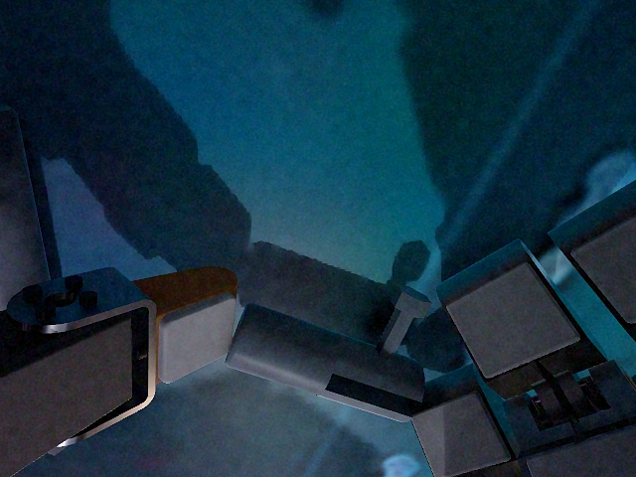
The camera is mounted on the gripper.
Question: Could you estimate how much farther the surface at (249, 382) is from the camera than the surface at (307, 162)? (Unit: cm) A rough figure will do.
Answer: 4 centimetres

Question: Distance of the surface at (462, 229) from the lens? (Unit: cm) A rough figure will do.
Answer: 13 centimetres

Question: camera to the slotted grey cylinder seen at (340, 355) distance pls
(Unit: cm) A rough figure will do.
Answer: 12 centimetres

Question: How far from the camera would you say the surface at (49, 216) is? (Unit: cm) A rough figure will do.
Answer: 13 centimetres

